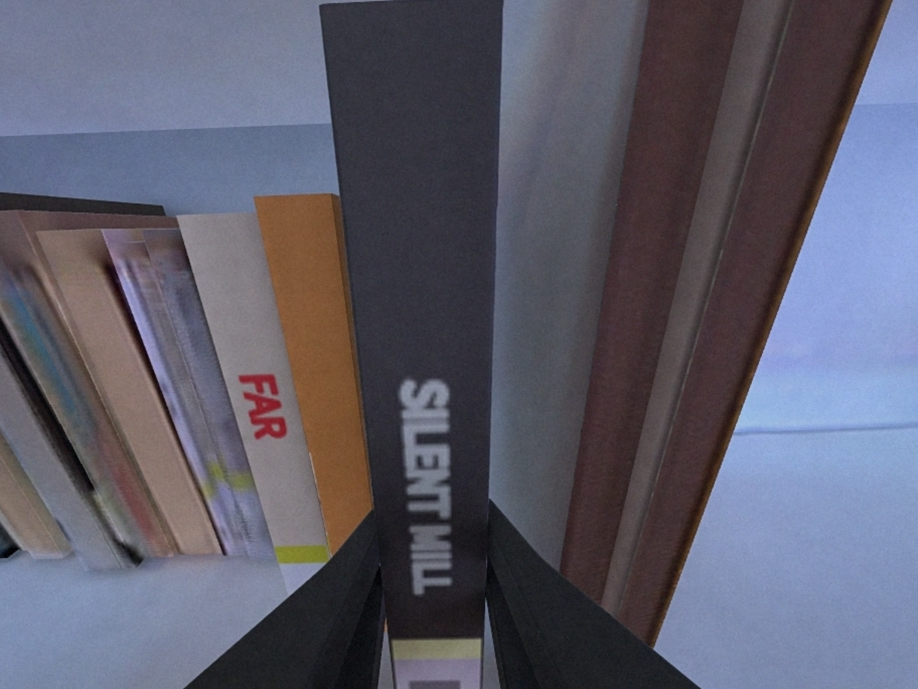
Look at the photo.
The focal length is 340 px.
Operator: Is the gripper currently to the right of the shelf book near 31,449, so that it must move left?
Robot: yep
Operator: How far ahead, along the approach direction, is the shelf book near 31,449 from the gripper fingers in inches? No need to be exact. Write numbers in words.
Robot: three inches
